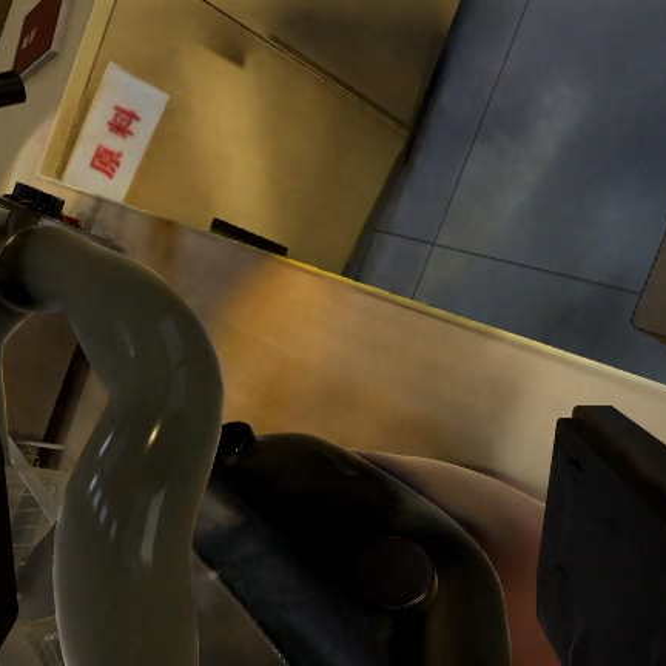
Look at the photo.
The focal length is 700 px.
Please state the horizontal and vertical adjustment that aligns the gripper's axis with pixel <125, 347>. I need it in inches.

left 1.1 in / up 0.1 in

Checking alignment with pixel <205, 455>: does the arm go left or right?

left

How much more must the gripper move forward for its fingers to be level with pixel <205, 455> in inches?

1.7 in

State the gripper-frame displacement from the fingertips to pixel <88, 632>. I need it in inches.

left 1.2 in / down 1.4 in / forward 1.0 in

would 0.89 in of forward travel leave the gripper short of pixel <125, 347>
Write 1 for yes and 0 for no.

1

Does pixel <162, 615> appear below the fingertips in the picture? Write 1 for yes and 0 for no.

1

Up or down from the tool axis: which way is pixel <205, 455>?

down

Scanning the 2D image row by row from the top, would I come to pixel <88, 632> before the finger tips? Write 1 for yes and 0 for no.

0

